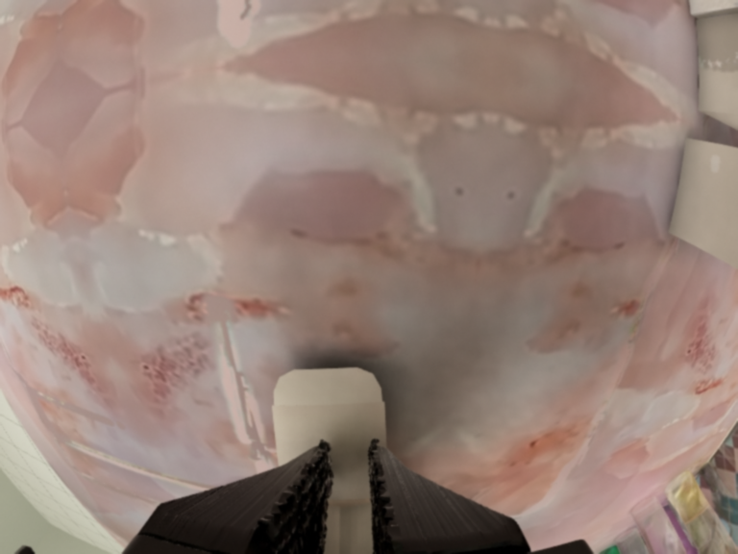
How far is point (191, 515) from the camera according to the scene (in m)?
0.043

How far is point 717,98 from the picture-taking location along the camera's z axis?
0.076 meters

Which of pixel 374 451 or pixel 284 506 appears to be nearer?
pixel 284 506

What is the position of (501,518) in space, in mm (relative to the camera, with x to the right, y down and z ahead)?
(21, 39, 45)

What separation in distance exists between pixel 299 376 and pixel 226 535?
0.261 feet

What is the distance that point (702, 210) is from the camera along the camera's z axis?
0.292ft

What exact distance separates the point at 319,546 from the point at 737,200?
175 mm

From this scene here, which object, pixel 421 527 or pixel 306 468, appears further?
pixel 306 468

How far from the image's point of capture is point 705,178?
8.6cm

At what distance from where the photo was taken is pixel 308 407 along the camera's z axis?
0.387 ft

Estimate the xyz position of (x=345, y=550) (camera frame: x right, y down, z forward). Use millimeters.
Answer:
(-8, 96, 99)

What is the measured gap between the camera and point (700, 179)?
0.089 meters

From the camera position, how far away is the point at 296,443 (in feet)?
0.382

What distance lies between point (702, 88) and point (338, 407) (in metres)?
0.192

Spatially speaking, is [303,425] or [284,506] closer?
[284,506]

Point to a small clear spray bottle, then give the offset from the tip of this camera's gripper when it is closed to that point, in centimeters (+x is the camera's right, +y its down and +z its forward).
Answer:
(663, 538), offset (25.0, 15.2, 4.8)

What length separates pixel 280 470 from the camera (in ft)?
0.247
